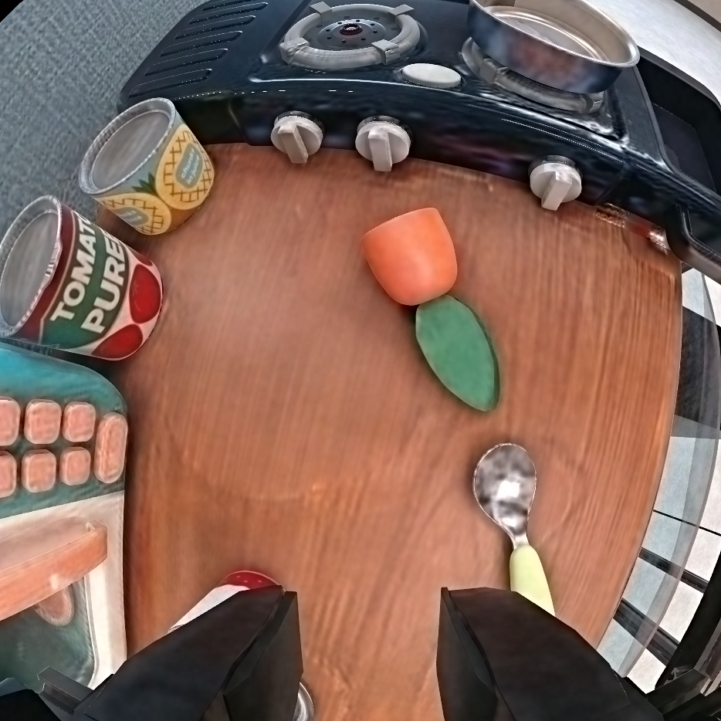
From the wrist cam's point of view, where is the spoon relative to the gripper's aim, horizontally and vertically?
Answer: right by 6.0 centimeters and up by 2.1 centimeters
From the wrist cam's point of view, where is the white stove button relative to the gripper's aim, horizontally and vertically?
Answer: right by 2.3 centimeters and up by 21.2 centimeters
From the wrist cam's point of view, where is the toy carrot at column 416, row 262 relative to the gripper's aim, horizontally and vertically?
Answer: right by 1.8 centimeters and up by 10.7 centimeters
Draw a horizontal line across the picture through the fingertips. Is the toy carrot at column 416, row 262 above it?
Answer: yes
